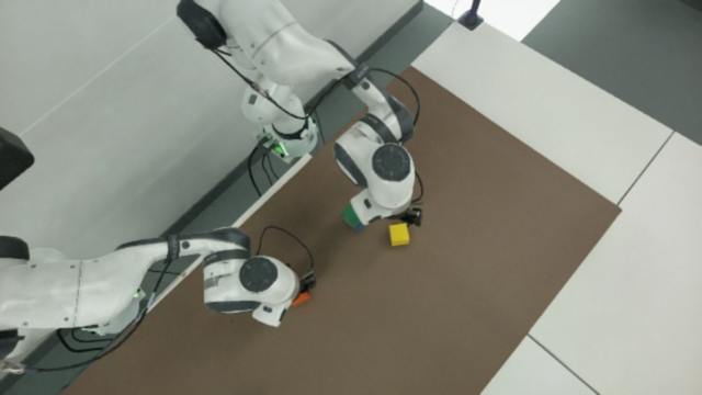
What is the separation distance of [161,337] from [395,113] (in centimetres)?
90.3

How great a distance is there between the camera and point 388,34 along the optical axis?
88.03 inches

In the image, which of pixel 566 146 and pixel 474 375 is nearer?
pixel 474 375

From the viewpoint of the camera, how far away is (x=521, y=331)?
0.97 metres

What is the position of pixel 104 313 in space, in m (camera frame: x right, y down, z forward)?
(-0.409, 0.192, 0.618)

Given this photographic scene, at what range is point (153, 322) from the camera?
107.3 centimetres

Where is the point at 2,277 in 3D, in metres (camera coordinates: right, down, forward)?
(-0.524, 0.120, 0.560)

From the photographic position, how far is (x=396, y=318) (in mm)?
1016

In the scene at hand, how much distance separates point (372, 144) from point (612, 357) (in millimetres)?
846

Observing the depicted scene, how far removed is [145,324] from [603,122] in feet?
4.98

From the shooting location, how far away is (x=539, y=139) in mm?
1171

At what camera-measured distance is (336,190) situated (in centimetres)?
115.9

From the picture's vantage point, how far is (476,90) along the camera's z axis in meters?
1.25

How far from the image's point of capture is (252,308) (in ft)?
2.50

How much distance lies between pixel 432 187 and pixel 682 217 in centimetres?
69.7

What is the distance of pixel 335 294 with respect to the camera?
105.4 centimetres

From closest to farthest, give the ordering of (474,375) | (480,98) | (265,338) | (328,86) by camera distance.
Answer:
1. (474,375)
2. (265,338)
3. (480,98)
4. (328,86)

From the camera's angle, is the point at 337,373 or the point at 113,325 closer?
the point at 337,373

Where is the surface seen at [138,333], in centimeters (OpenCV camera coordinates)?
(-60.7, 38.7, 106.4)

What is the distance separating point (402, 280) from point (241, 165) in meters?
1.26

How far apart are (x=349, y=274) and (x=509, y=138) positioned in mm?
655

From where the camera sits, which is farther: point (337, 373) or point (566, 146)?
point (566, 146)

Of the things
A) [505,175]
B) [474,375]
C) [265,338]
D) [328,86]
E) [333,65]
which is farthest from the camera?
[328,86]
